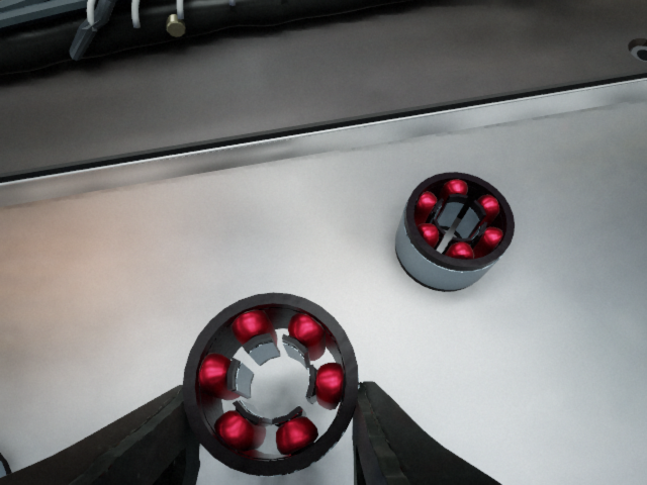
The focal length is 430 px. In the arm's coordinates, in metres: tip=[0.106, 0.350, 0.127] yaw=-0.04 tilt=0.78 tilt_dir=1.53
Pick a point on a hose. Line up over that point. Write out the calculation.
Hose: at (79, 42)
Spot straight below the gripper: (290, 417)
Offset right in the picture ≈ -0.082 m
Offset up in the picture ≈ 0.131 m
Picture right, in the arm's axes = (cos(yaw), sin(yaw)) = (cos(-0.04), sin(-0.04)) = (0.999, -0.040)
Picture up, in the arm's axes = (-sin(yaw), cos(yaw)) = (0.040, 0.999)
Move = offset right × picture right + offset up × picture up = -0.082 × (0.999, -0.040) + 0.131 × (0.040, 0.999) = (-0.077, 0.134) m
Target = tip + move = (0.106, 0.350) + (-0.077, 0.134) = (0.029, 0.484) m
Length of the move = √((-0.077)² + 0.134²) = 0.155 m
Already lined up (within 0.02 m)? 0.155 ≥ 0.02, so no
